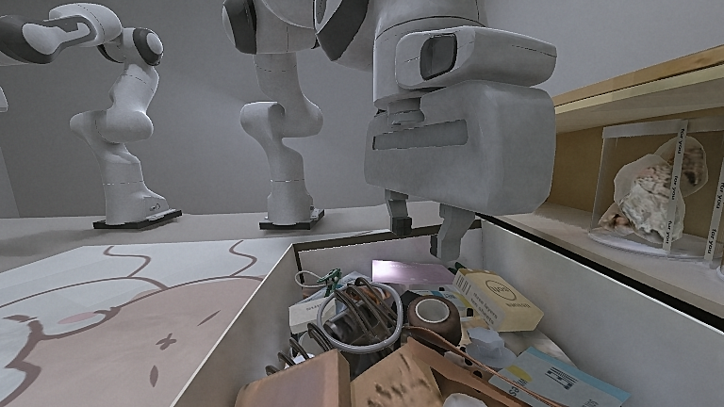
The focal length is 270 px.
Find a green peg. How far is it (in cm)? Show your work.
Position in the image: (332, 272)
Edge pixels: (298, 285), (338, 282)
Span in the image = √((338 - 298)² + (285 - 282)²) = 40 px
True span ≈ 5.1 cm
Distance from the camera = focal length · true span / span in the image = 270 · 5.1 / 40 = 34.4 cm
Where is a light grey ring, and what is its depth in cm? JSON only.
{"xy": [391, 340], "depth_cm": 22.6}
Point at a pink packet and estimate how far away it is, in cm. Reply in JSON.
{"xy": [438, 273], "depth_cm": 34.4}
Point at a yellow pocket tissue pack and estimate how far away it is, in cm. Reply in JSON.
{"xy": [496, 292], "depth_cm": 27.0}
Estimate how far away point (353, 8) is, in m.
0.215
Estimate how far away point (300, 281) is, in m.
0.380
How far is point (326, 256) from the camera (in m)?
0.376
